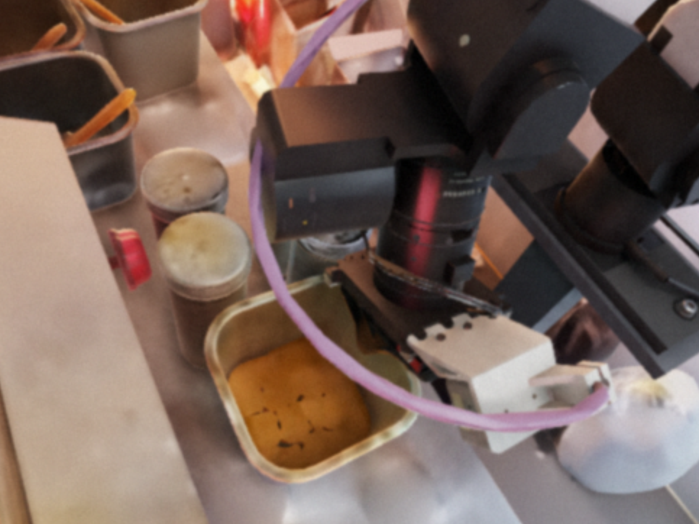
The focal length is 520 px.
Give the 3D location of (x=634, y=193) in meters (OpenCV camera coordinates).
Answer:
(0.186, -0.045, 0.344)

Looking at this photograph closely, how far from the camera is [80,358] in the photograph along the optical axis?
255mm

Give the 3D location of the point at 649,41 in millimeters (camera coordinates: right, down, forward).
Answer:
(165, -122, 292)

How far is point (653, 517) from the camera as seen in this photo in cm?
125.4

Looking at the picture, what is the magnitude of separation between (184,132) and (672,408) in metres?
1.023

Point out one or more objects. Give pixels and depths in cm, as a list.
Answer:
- orange brush (123, 104): 45.9 cm
- small red knob (123, 242): 37.8 cm

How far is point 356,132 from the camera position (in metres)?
0.223

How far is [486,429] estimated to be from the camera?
8.18 inches

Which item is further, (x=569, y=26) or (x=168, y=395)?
(x=168, y=395)

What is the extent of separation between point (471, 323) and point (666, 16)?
0.193m

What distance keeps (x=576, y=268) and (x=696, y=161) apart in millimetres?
118

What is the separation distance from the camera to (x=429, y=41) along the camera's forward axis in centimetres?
22.2

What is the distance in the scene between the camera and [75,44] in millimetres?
513

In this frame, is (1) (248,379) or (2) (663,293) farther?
(1) (248,379)

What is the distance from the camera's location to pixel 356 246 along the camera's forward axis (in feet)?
1.259

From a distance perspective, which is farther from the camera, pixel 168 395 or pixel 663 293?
pixel 168 395

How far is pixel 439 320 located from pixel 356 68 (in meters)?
1.335

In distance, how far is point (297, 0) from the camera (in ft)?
5.543
